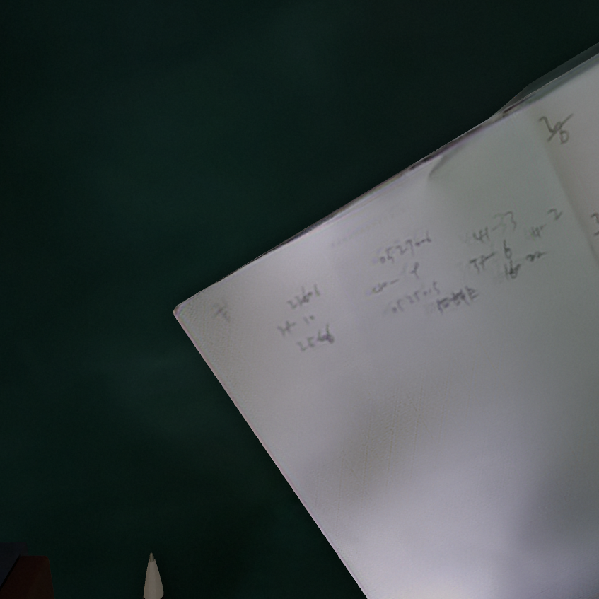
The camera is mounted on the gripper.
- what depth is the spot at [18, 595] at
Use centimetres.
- Approx. 7.2 centimetres
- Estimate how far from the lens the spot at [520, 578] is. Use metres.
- Approx. 0.270 metres
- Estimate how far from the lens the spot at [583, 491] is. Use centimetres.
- Approx. 26.0 centimetres
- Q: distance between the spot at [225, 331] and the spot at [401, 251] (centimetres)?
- Approx. 6.9 centimetres
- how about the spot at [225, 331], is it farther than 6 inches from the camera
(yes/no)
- Yes
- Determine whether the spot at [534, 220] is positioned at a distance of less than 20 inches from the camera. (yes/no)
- Yes
